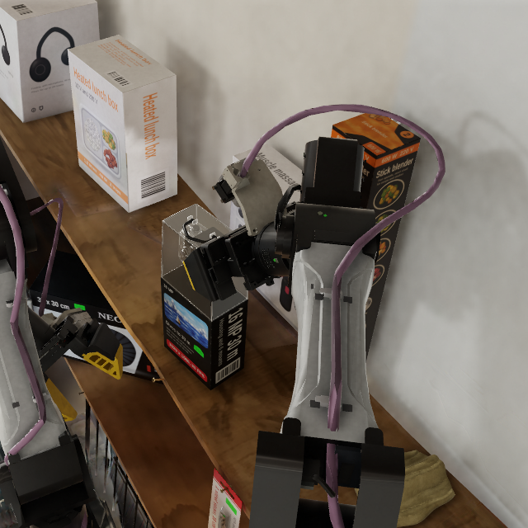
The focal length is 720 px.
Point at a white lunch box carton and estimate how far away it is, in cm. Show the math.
Pixel: (123, 114)
Edge pixels: (119, 34), (136, 210)
Span in pixels = sqrt((136 - 119)^2 + (210 - 34)^2) = 177 px
Physical span ≈ 29.6 cm
Distance from the camera = focal length * physical span / span in pixels = 720 * 29.6 / 177 = 120.4 cm
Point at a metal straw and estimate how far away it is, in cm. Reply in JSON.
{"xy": [228, 517], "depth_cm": 88.8}
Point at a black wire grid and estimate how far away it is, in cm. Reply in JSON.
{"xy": [147, 526], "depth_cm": 228.4}
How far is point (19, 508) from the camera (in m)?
0.73
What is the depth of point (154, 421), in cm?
138.3
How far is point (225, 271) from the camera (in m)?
0.75
